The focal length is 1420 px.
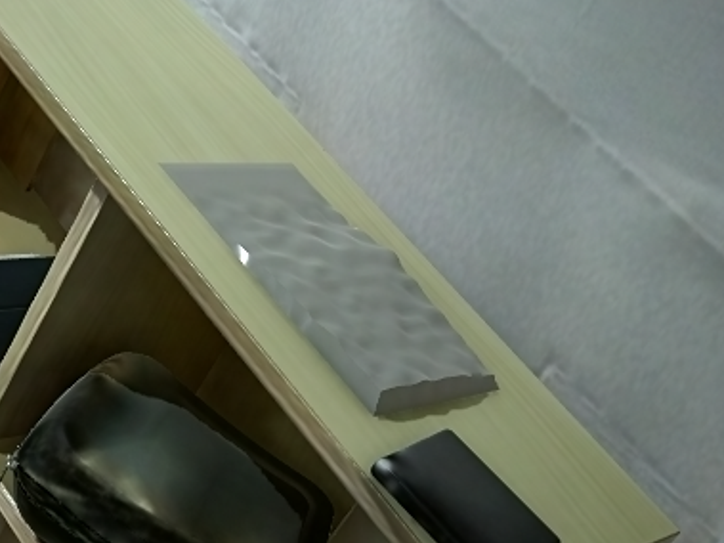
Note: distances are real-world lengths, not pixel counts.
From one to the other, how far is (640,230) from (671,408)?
13.2 cm

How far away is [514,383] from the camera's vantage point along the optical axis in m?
1.039

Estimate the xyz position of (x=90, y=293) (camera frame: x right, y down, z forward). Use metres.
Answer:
(-0.205, 0.017, 1.064)

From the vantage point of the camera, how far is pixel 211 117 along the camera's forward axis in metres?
1.122

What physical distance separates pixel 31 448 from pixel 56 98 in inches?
9.92

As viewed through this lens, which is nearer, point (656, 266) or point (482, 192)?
point (656, 266)

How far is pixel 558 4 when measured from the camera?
108.4cm

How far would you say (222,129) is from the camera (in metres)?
1.116

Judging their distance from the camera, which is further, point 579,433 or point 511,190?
point 511,190

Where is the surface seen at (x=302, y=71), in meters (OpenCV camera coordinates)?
(-0.052, -0.176, 1.250)

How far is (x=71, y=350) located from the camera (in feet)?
3.616

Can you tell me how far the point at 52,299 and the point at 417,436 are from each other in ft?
1.000

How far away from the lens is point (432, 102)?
3.817 ft

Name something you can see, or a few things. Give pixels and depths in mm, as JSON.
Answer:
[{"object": "grey slab", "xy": [255, 203], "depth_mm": 1041}, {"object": "black pouch", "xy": [222, 511], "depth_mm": 1016}, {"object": "small wallet", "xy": [455, 473], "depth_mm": 877}]

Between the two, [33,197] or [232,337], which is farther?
[33,197]

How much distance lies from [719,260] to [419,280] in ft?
0.729

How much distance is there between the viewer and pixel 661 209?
104.0 cm

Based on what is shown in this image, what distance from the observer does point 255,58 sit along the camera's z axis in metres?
1.285
